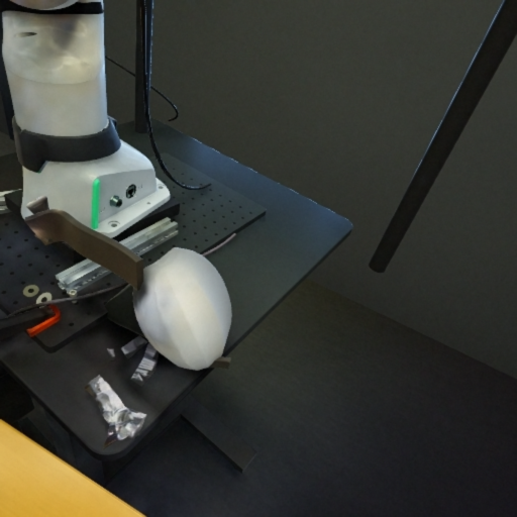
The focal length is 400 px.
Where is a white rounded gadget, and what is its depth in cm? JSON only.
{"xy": [184, 332], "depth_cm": 41.0}
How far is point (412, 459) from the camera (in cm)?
148.7
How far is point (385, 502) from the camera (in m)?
1.351
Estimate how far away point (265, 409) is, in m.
1.519
